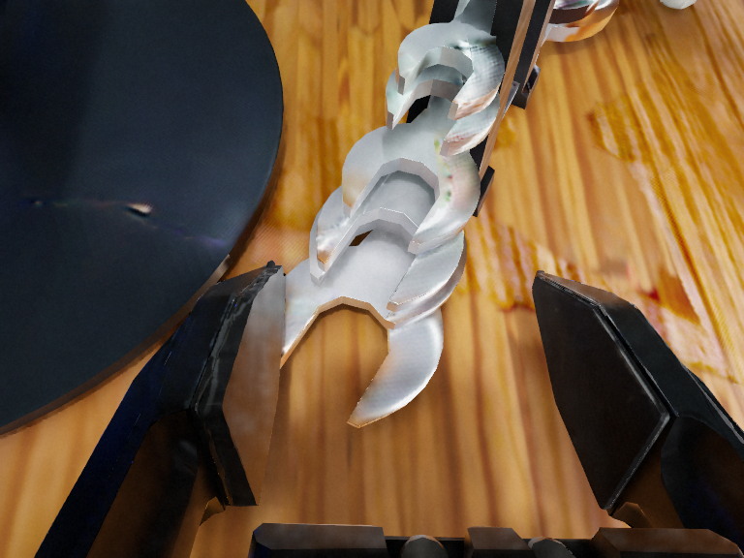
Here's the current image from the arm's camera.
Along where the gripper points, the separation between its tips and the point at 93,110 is 41 mm.
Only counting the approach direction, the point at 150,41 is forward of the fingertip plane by 68 mm.
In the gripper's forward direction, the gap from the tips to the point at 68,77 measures 51 mm.
